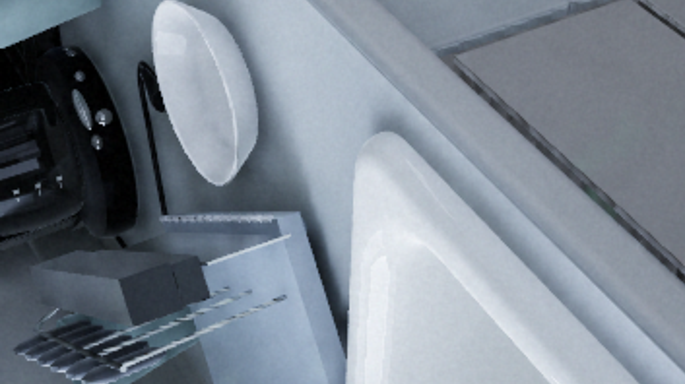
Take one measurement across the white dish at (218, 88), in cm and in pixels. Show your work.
Physical size ≈ 14.3 cm
Edges: (182, 2), (232, 179)
Size in the image = sqrt((232 - 182)^2 + (179 - 2)^2) = 184 px
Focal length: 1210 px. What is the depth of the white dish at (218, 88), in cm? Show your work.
Depth = focal length * physical size / size in the image = 1210 * 14.3 / 184 = 94.0 cm
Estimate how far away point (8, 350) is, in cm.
133.8
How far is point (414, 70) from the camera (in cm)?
74.9
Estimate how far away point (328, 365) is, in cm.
90.1
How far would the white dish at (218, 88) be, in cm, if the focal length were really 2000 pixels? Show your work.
Depth = focal length * physical size / size in the image = 2000 * 14.3 / 184 = 155.4 cm
